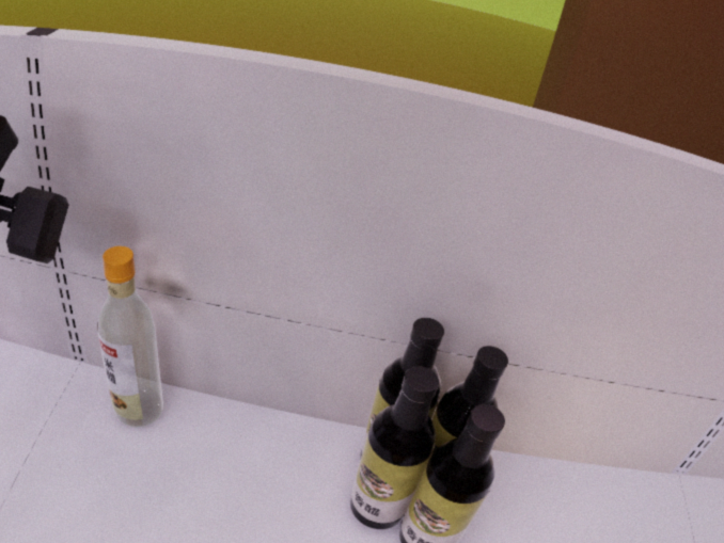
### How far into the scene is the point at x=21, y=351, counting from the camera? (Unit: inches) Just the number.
31.2

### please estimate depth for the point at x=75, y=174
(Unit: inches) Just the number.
24.0

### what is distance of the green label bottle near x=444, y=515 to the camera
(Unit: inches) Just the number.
22.9

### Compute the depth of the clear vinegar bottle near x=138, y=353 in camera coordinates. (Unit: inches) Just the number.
25.9

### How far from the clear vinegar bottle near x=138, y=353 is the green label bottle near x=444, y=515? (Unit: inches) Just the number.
14.9

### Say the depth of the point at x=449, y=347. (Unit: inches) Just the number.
27.3

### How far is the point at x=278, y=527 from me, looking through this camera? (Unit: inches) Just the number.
26.1

